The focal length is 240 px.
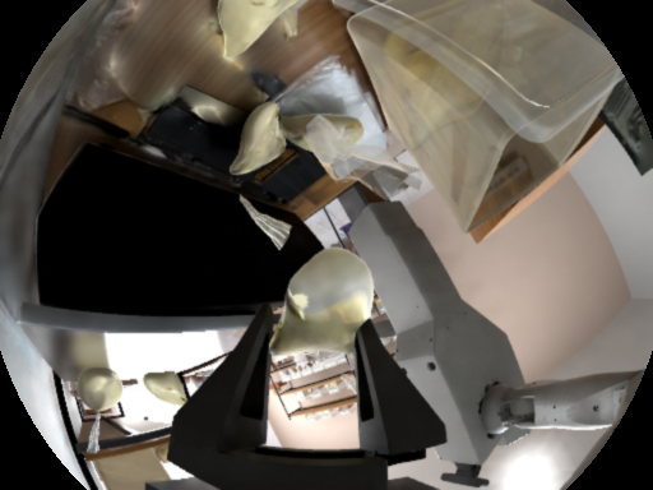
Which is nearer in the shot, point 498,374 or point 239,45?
point 239,45

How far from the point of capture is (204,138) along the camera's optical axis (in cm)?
21.1

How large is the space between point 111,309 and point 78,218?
69 millimetres

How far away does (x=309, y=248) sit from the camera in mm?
374

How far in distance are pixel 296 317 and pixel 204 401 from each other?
5.1cm

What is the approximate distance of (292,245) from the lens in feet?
1.11

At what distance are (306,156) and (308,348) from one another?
262mm

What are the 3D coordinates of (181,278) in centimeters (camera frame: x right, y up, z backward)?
(-11.5, -2.7, -16.2)

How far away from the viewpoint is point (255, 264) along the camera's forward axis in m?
0.25

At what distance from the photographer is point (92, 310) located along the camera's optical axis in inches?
3.72

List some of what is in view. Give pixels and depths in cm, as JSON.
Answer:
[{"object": "small bag", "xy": [328, 323], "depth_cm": 9.4}]

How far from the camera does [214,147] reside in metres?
0.23

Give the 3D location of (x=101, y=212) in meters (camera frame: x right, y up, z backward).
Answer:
(-0.168, 0.024, -0.118)

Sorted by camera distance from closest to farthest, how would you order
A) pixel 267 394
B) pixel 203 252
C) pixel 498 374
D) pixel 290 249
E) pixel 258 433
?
pixel 258 433, pixel 267 394, pixel 203 252, pixel 290 249, pixel 498 374

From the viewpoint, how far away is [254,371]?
105 millimetres

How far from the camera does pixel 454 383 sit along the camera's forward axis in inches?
18.34

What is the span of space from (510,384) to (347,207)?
34.10 inches

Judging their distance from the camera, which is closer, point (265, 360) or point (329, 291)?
point (329, 291)
